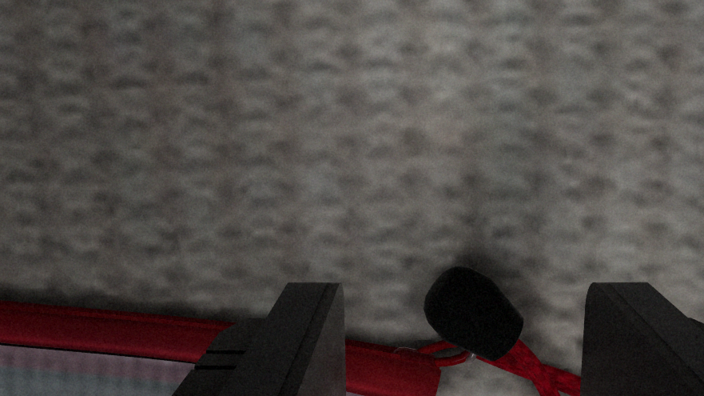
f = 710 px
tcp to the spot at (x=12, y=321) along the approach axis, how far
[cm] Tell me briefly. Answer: Something like 3.7 cm.
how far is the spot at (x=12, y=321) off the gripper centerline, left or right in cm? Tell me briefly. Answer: Roughly 7.9 cm to the left.
